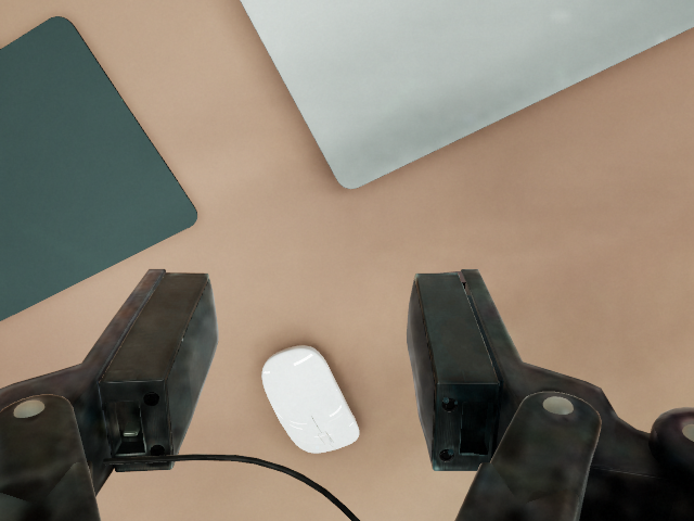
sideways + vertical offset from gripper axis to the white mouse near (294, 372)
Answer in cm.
It's 3.4 cm left and 21.1 cm down in the gripper's frame.
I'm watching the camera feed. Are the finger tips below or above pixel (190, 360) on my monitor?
In the image, the finger tips are above pixel (190, 360).
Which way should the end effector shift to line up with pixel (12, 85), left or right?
Pretty sure it's left.
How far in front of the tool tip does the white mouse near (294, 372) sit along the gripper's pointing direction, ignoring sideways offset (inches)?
Still 11.3 in.
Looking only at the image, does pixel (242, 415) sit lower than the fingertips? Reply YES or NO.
YES.
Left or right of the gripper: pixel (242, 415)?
Left, I think.
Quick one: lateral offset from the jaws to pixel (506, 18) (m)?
Looks like 0.109 m right.
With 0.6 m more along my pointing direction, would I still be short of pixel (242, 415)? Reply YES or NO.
NO
